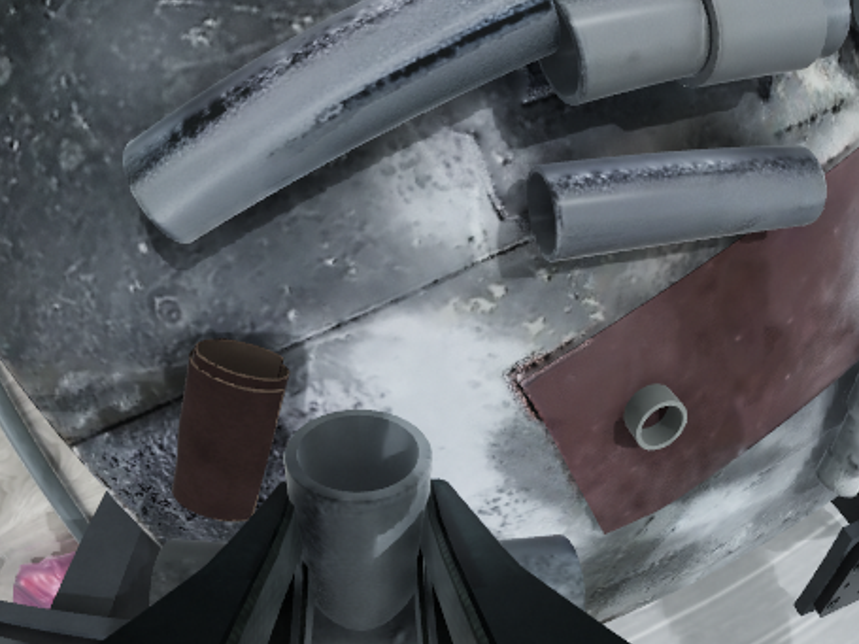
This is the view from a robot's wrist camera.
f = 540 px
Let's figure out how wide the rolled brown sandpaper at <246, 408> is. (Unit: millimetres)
32
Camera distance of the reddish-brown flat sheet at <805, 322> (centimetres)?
16.9
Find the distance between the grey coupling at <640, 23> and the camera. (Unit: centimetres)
10.0
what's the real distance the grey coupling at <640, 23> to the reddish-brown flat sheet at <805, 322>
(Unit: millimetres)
148
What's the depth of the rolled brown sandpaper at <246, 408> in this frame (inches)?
6.2
